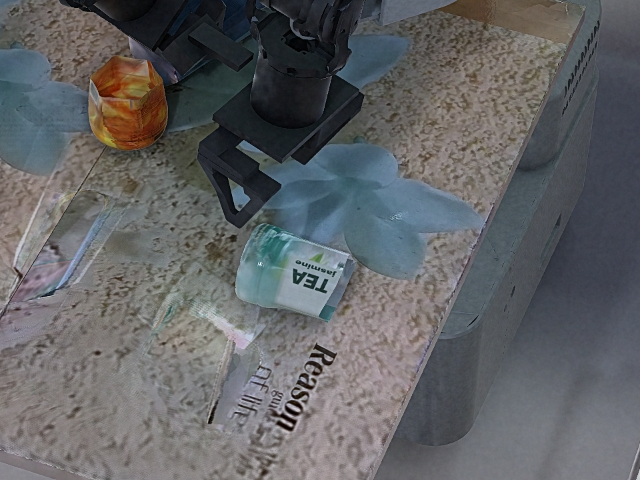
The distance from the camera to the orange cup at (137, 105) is 7.1 ft.
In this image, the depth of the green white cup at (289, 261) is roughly 6.7 ft.
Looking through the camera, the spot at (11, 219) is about 7.1 ft away.
